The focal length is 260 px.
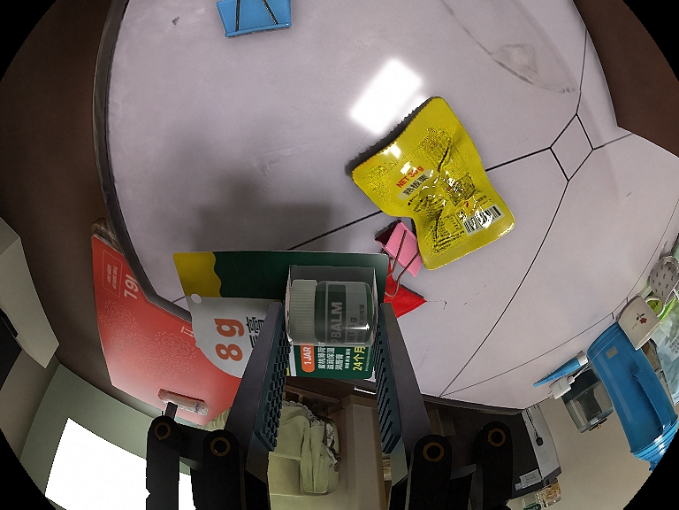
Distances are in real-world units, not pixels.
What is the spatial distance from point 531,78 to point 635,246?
1.109 feet

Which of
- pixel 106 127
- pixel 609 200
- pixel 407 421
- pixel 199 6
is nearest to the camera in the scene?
pixel 407 421

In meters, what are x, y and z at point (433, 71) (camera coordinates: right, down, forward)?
(0.059, -0.115, 0.129)

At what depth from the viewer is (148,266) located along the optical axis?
0.215 metres

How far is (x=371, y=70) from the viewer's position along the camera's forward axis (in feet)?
0.429

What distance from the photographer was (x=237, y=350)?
148mm

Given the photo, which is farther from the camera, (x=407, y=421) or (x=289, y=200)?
(x=289, y=200)

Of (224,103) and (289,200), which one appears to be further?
(289,200)

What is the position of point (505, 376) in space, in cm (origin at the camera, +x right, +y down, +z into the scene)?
(30.4, 22.3, 37.8)

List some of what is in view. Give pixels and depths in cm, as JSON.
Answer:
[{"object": "pink binder clip", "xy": [405, 244], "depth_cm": 19.3}, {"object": "white flower mug", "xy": [625, 320], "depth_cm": 28.5}, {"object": "white charger", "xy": [560, 386], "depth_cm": 42.8}, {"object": "yellow snack packet", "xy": [428, 181], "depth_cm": 16.1}, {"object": "blue cream tube", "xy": [573, 362], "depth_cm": 37.2}, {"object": "blue thermos", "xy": [617, 350], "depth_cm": 29.4}]

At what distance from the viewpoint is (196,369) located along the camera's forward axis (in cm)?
48.4

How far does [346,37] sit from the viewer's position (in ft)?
0.388

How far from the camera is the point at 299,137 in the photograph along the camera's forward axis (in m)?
0.156

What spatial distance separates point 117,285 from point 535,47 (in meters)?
0.600

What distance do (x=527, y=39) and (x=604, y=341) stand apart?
0.593 metres

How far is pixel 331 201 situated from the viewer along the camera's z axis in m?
0.183

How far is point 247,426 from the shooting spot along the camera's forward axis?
0.211 ft

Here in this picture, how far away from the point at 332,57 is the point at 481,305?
0.874ft
